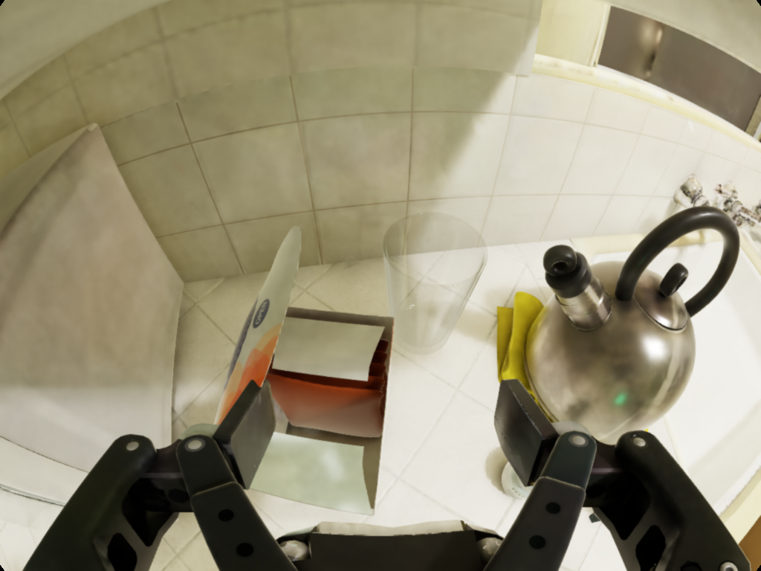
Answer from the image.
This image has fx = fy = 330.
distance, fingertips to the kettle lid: 0.26 m.
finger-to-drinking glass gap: 0.13 m.
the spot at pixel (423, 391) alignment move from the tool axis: Right 0.04 m; down 0.11 m.
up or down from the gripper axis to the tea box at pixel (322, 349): Down.
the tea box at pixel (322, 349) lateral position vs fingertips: Left 0.04 m.
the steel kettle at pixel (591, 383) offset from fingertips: Right 0.18 m; down 0.06 m; forward 0.09 m.
